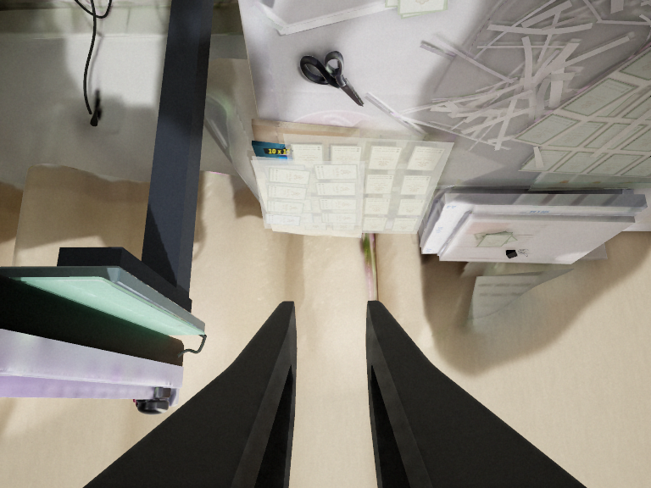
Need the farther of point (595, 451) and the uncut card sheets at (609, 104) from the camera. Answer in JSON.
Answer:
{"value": "point (595, 451)"}
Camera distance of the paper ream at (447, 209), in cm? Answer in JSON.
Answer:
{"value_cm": 79.7}
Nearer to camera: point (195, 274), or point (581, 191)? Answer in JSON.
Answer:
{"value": "point (581, 191)"}
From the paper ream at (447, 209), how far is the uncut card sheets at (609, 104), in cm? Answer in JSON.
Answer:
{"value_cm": 27.9}
